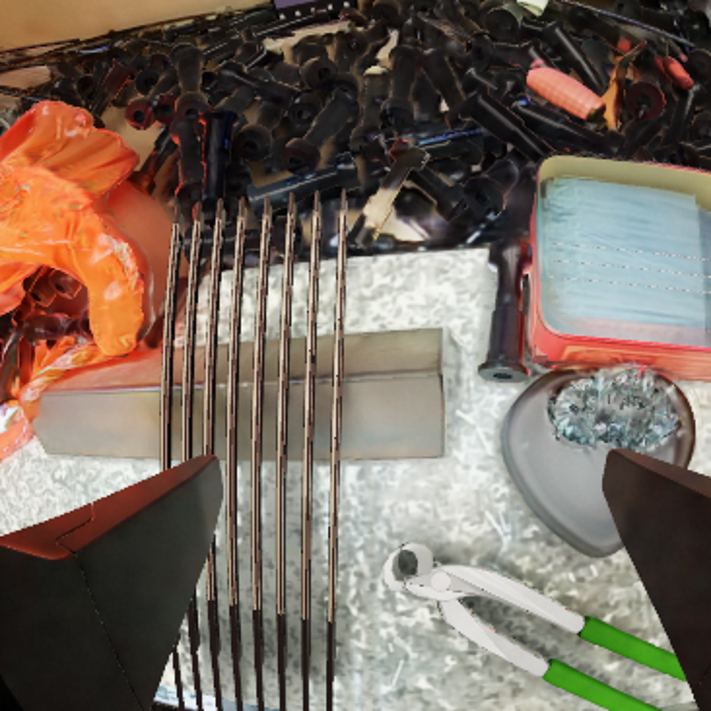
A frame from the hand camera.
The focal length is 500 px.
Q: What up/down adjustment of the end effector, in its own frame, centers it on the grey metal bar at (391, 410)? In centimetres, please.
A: down: 3.3 cm
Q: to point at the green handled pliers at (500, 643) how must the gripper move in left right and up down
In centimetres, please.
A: right: 5.1 cm, then down: 13.0 cm
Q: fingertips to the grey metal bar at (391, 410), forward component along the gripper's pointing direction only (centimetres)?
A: roughly 12.5 cm
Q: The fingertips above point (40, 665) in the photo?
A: yes
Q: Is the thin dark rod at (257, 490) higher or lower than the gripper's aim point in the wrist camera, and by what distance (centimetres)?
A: down: 6.8 cm
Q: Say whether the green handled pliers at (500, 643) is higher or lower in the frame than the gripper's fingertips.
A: lower
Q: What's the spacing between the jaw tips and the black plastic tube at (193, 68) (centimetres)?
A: roughly 35.9 cm
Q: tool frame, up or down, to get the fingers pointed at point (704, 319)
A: up
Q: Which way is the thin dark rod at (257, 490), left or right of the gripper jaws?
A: left
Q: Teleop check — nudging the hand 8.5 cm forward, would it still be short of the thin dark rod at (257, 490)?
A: yes
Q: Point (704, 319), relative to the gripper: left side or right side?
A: right
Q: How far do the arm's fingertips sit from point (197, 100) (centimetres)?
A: roughly 31.7 cm
